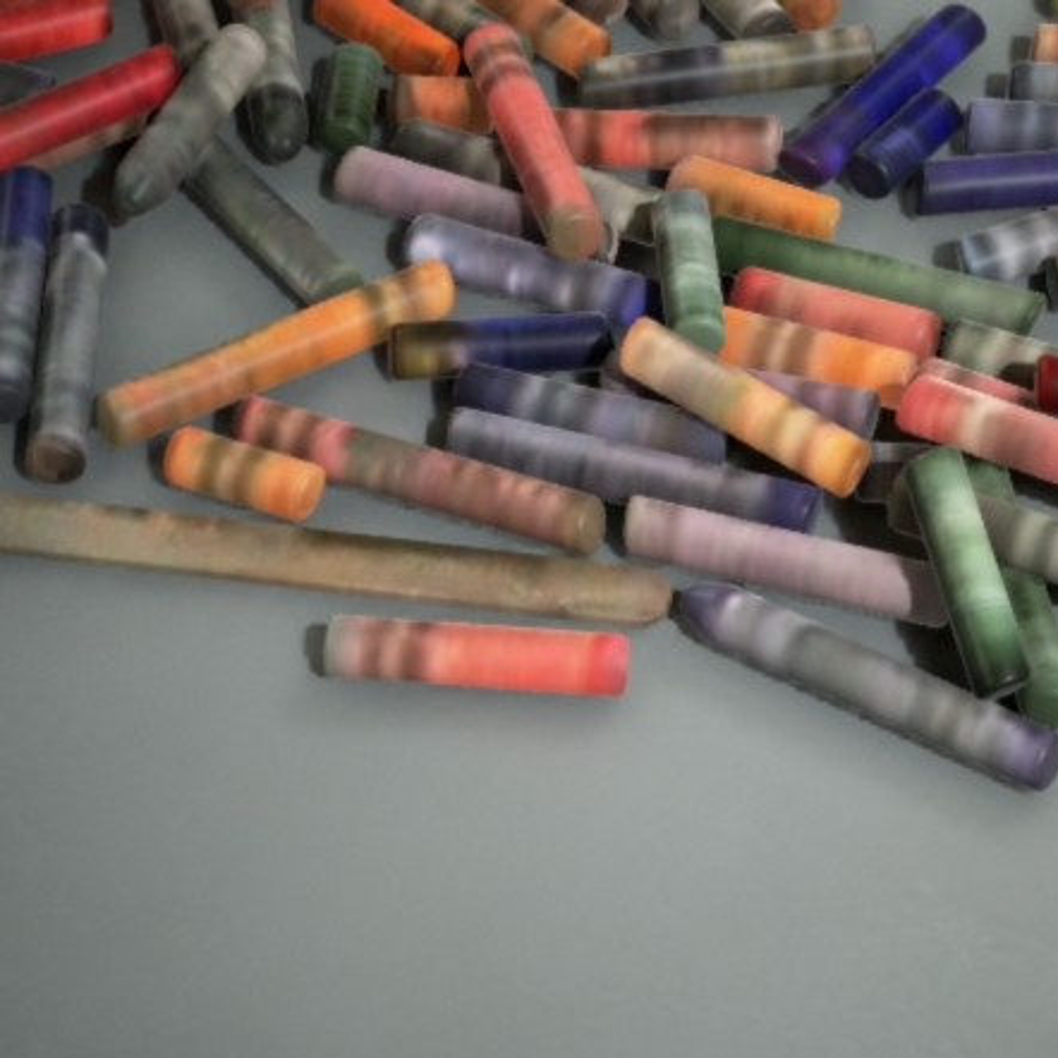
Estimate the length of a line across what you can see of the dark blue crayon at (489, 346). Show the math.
Physical span ≈ 3.1 cm
Edge pixels: (388, 351), (615, 340)
Span in pixels = √((615 - 388)² + (351 - 340)²) = 227 px
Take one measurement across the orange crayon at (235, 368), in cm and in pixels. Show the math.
Physical span ≈ 5.3 cm
Edge pixels: (98, 425), (452, 281)
Span in pixels = √((452 - 98)² + (425 - 281)²) = 382 px
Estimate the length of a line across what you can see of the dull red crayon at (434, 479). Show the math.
Physical span ≈ 5.4 cm
Edge pixels: (232, 420), (605, 530)
Span in pixels = √((605 - 232)² + (530 - 420)²) = 389 px
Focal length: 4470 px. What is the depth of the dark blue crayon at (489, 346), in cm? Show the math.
Depth = focal length · physical span / span in pixels = 4470 · 3.1 / 227 = 61.0 cm
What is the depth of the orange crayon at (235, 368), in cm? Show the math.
Depth = focal length · physical span / span in pixels = 4470 · 5.3 / 382 = 62.0 cm
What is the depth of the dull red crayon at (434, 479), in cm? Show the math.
Depth = focal length · physical span / span in pixels = 4470 · 5.4 / 389 = 62.1 cm
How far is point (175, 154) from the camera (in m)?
0.631
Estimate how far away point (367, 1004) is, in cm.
55.3
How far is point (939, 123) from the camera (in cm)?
65.1
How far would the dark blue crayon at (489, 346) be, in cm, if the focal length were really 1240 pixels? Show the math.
Depth = focal length · physical span / span in pixels = 1240 · 3.1 / 227 = 16.9 cm
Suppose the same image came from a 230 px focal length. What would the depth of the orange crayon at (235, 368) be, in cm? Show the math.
Depth = focal length · physical span / span in pixels = 230 · 5.3 / 382 = 3.2 cm
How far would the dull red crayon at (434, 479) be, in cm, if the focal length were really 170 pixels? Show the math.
Depth = focal length · physical span / span in pixels = 170 · 5.4 / 389 = 2.4 cm
